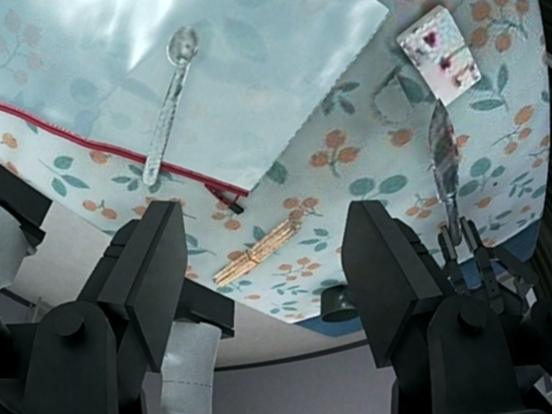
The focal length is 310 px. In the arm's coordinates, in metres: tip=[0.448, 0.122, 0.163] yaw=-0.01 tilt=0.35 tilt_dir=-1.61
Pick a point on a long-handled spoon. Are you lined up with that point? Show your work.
Long-handled spoon: at (182, 50)
Going straight down, the gripper lands at: (258, 17)
Offset right in the image: about -0.059 m
Offset up in the image: about -0.024 m
Image right, in the arm's axes = (cos(yaw), sin(yaw)) = (cos(-0.01), sin(-0.01)) = (1.000, -0.010)
Image up, in the arm's axes = (-sin(yaw), cos(yaw)) = (0.010, 1.000)
Move = offset right * image right + offset up * image up = -0.059 * (1.000, -0.010) + (-0.024) * (0.010, 1.000) = (-0.059, -0.023) m
Goal = tip + move = (0.448, 0.122) + (-0.059, -0.023) = (0.389, 0.099) m
Distance to move = sqrt((-0.059)^2 + (-0.023)^2) = 0.063 m
Lined up (within 0.02 m)? 0.063 >= 0.02, so no
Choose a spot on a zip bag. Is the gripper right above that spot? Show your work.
Zip bag: at (106, 72)
Going straight down, the gripper lands at: (258, 17)
Offset right in the image: about -0.129 m
Offset up in the image: about -0.038 m
Image right, in the arm's axes = (cos(yaw), sin(yaw)) = (cos(-0.01), sin(-0.01)) = (1.000, -0.010)
Image up, in the arm's axes = (-sin(yaw), cos(yaw)) = (0.010, 1.000)
Move = offset right * image right + offset up * image up = -0.129 * (1.000, -0.010) + (-0.038) * (0.010, 1.000) = (-0.129, -0.037) m
Goal = tip + move = (0.448, 0.122) + (-0.129, -0.037) = (0.319, 0.085) m
Distance to move = sqrt((-0.129)^2 + (-0.037)^2) = 0.134 m
Lined up (within 0.02 m)? 0.134 >= 0.02, so no
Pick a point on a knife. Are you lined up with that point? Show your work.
Knife: at (449, 181)
Going straight down, the gripper lands at: (258, 17)
Offset right in the image: about 0.160 m
Offset up in the image: about -0.098 m
Image right, in the arm's axes = (cos(yaw), sin(yaw)) = (cos(-0.01), sin(-0.01)) = (1.000, -0.010)
Image up, in the arm's axes = (-sin(yaw), cos(yaw)) = (0.010, 1.000)
Move = offset right * image right + offset up * image up = 0.160 * (1.000, -0.010) + (-0.098) * (0.010, 1.000) = (0.159, -0.100) m
Goal = tip + move = (0.448, 0.122) + (0.159, -0.100) = (0.607, 0.022) m
Distance to move = sqrt(0.159^2 + (-0.100)^2) = 0.188 m
Lined up (within 0.02 m)? 0.188 >= 0.02, so no
